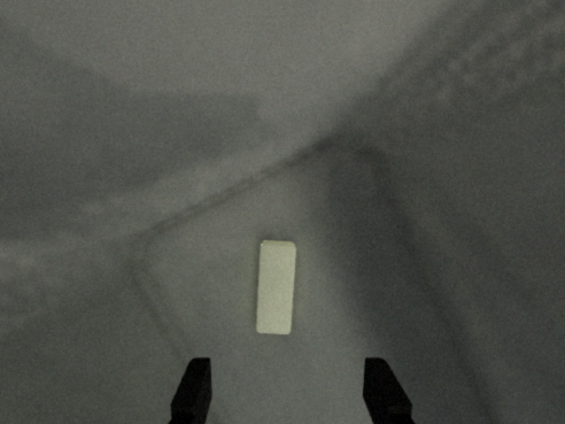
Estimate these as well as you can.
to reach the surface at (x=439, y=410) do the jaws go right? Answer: yes
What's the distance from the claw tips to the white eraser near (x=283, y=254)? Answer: 98 mm
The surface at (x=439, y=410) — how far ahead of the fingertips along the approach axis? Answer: 101 mm
